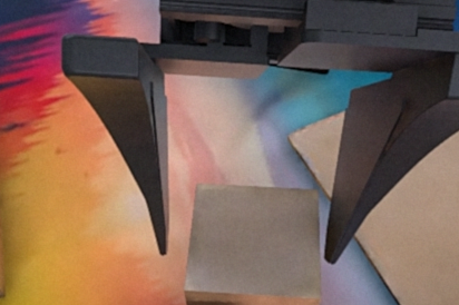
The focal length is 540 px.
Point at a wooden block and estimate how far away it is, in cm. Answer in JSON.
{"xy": [234, 226], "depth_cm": 24.4}
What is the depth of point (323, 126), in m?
0.344
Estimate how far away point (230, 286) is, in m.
0.228
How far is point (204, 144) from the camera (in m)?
0.348
